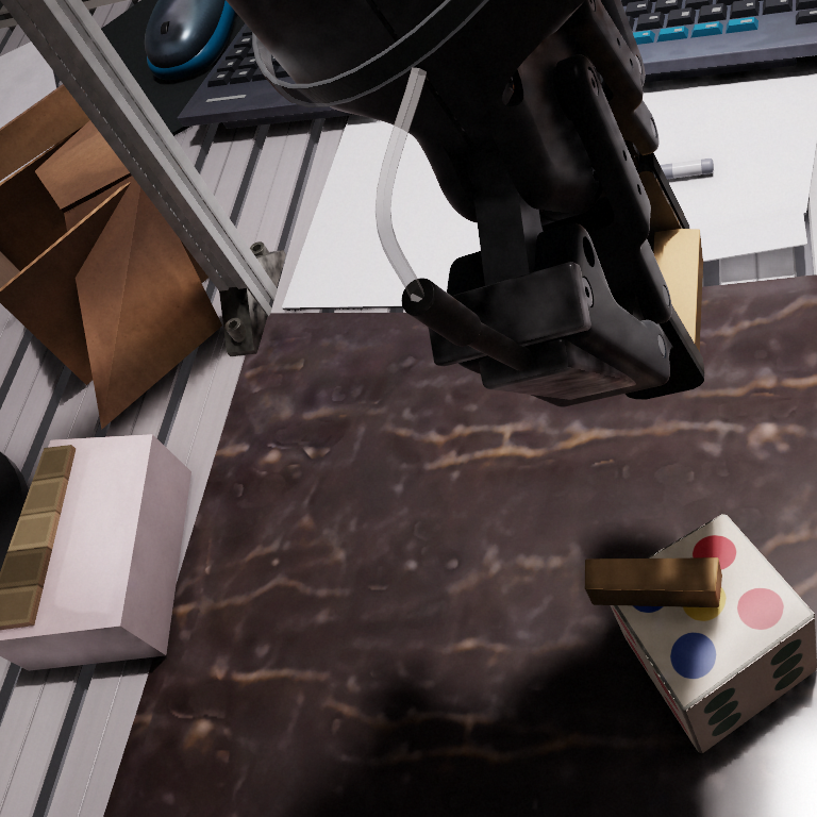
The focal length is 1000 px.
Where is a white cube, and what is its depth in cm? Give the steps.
Pixel: (731, 651)
Edge pixels: (649, 674), (781, 577)
Span in the image = sqrt((781 - 649)^2 + (674 - 577)^2) = 164 px
Real span ≈ 6.0 cm
Distance from the camera = focal length * real span / span in the image = 1000 * 6.0 / 164 = 36.6 cm
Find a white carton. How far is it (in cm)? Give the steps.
Pixel: (79, 542)
Edge pixels: (68, 665), (100, 437)
Span in the image = sqrt((100 - 68)^2 + (665 - 437)^2) = 230 px
Real span ≈ 11.5 cm
Distance from the camera = focal length * real span / span in the image = 1000 * 11.5 / 230 = 50.0 cm
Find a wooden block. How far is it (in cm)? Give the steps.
Pixel: (616, 578)
Edge pixels: (585, 582), (720, 582)
Span in the image = 720 - 585 = 135 px
Real span ≈ 4.7 cm
Distance from the camera = focal length * real span / span in the image = 1000 * 4.7 / 135 = 34.8 cm
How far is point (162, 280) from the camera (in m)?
0.57
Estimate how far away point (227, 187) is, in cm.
67.1
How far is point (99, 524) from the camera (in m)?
0.49
